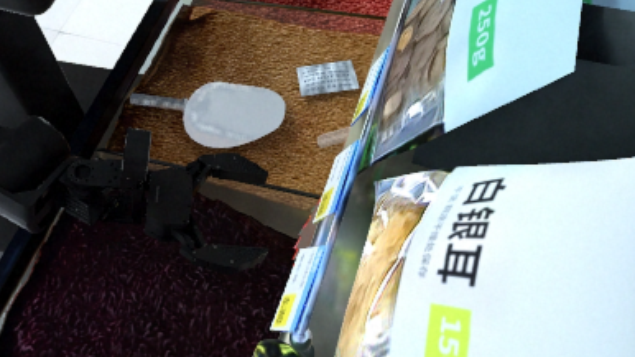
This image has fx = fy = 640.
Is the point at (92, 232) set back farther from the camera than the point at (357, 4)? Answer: No.
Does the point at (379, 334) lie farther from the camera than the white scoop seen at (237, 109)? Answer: No.
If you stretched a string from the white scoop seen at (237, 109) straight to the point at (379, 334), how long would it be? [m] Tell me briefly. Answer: I get 0.742 meters.
